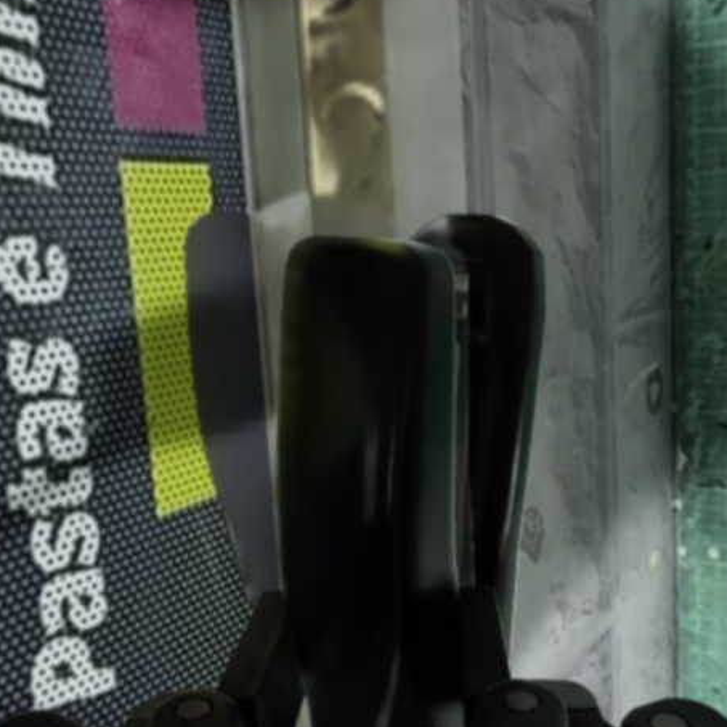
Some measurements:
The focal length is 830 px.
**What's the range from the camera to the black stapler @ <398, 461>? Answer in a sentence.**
The distance from the camera to the black stapler @ <398, 461> comes out to 0.130 m.

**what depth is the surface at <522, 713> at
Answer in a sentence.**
The camera sees the surface at <522, 713> at a depth of 0.106 m.

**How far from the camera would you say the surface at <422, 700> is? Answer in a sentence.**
The distance from the camera to the surface at <422, 700> is 0.143 m.

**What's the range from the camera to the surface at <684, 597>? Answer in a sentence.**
Seen from the camera, the surface at <684, 597> lies at a depth of 0.445 m.

